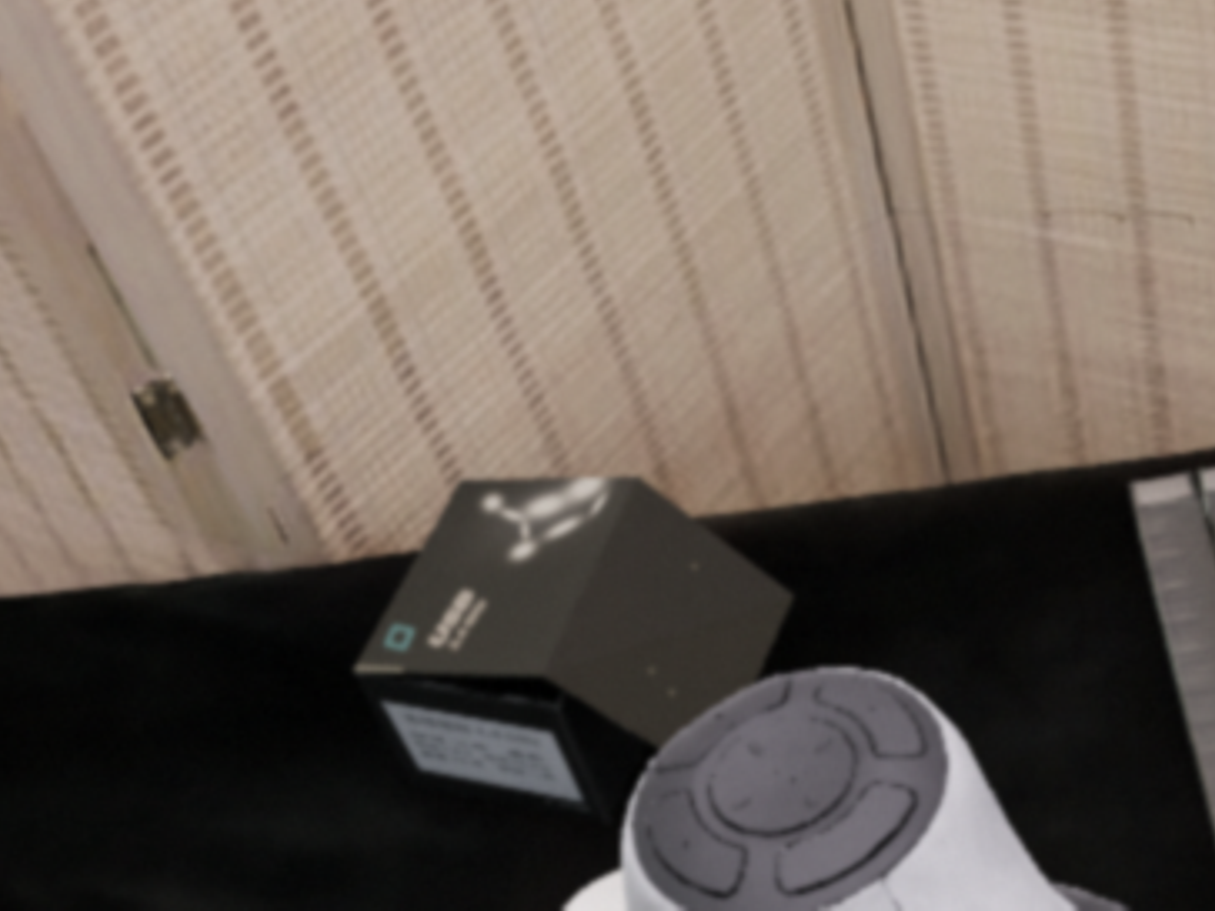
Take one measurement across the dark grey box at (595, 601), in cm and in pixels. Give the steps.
Physical span ≈ 15.8 cm
Edge pixels: (483, 800), (657, 492)
Apparent span = √((657 - 483)² + (800 - 492)²) = 354 px
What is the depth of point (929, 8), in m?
1.292
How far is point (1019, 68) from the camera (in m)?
1.284
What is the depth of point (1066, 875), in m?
0.837
